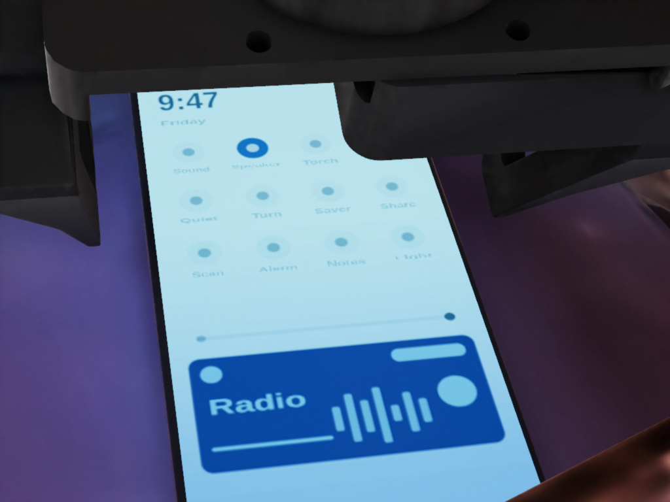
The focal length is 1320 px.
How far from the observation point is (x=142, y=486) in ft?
0.86

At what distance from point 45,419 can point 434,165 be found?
113 millimetres

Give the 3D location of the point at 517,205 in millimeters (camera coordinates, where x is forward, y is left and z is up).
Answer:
(287, -40, 10)

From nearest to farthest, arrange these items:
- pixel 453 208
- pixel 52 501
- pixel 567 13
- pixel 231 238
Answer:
1. pixel 567 13
2. pixel 52 501
3. pixel 231 238
4. pixel 453 208

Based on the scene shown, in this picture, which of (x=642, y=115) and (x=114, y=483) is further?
(x=114, y=483)

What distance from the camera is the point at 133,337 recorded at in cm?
28.9

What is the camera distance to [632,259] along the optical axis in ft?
1.09

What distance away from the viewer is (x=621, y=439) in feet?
0.93

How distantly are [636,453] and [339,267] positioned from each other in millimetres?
115

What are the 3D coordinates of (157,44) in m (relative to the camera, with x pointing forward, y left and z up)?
(0.193, 0.026, 0.030)

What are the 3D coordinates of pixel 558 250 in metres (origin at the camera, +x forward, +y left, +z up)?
(0.323, -0.055, 0.000)

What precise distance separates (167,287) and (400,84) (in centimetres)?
10.3

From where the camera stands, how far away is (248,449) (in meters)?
0.26

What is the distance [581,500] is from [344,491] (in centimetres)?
7.6

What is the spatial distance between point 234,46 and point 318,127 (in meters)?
0.14

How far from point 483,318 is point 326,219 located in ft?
0.15

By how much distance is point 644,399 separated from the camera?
293 mm

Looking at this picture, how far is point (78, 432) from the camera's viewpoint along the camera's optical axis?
10.58 inches

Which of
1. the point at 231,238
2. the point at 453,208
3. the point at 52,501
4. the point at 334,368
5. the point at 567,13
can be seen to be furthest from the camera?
the point at 453,208

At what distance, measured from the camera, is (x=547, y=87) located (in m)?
0.21

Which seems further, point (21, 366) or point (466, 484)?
point (21, 366)

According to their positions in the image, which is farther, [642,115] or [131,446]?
[131,446]

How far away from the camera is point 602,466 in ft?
0.62
